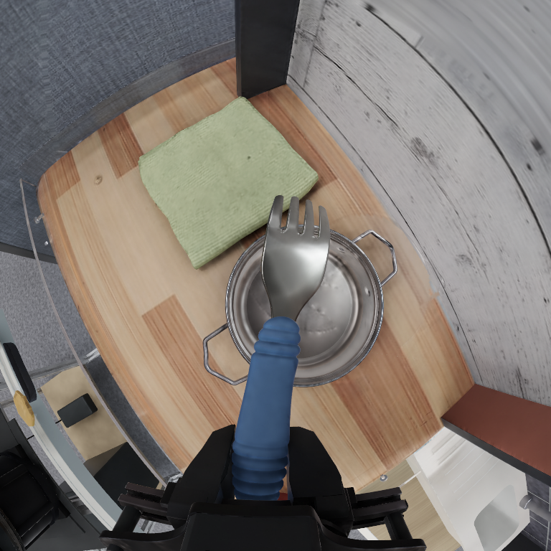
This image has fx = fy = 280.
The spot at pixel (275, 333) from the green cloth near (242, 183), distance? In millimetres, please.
Approximately 124 mm.

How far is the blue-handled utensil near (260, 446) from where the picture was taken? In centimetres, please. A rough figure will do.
Approximately 9 cm.

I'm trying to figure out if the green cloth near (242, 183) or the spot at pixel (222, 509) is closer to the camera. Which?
The spot at pixel (222, 509).

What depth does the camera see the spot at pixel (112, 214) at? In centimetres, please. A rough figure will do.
Approximately 19 cm.

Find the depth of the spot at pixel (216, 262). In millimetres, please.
Approximately 191 mm.

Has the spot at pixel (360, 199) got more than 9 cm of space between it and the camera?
Yes.

